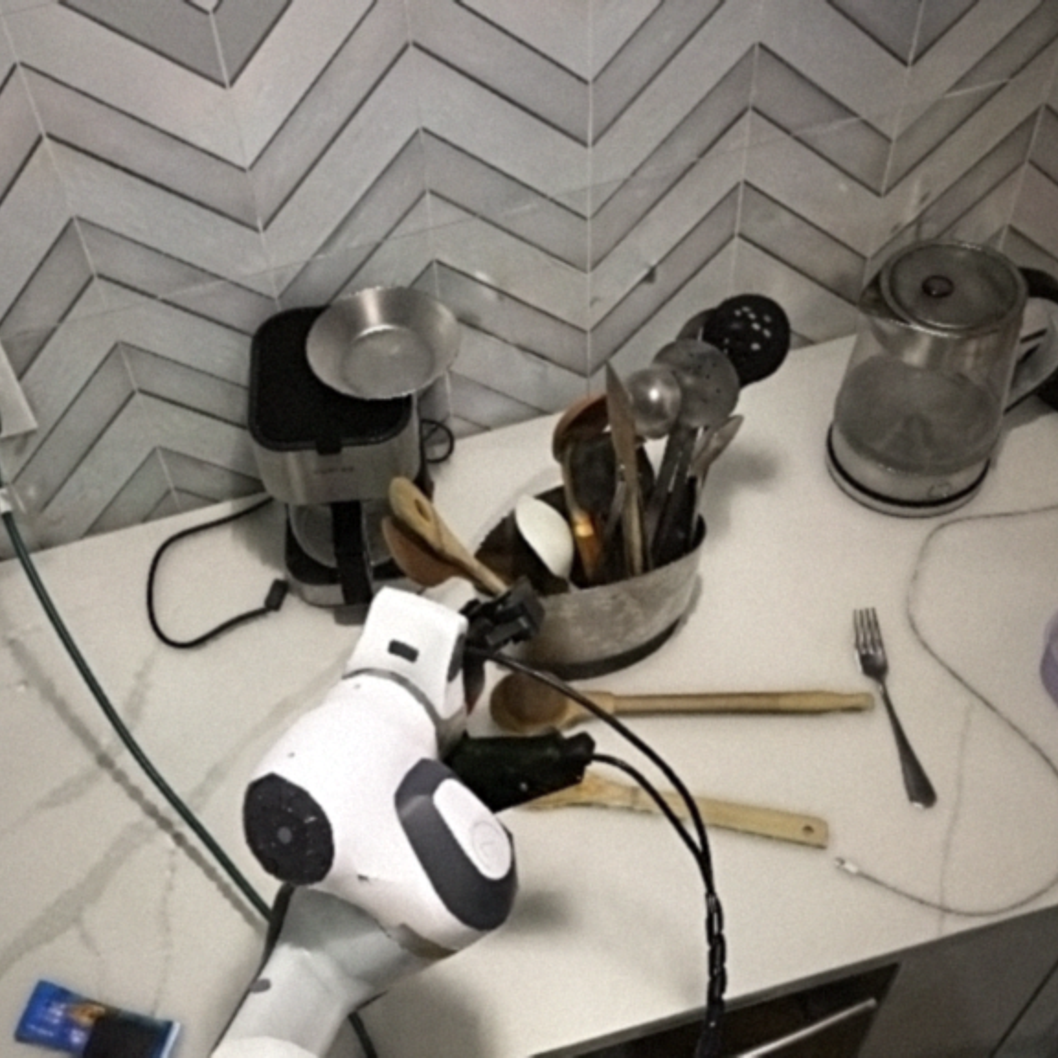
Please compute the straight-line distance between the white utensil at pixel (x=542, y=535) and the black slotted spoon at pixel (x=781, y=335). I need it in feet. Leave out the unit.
0.8
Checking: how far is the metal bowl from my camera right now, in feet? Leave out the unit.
4.2
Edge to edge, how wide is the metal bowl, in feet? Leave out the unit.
0.4
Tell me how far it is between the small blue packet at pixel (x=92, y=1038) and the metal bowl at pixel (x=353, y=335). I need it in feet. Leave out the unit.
2.1
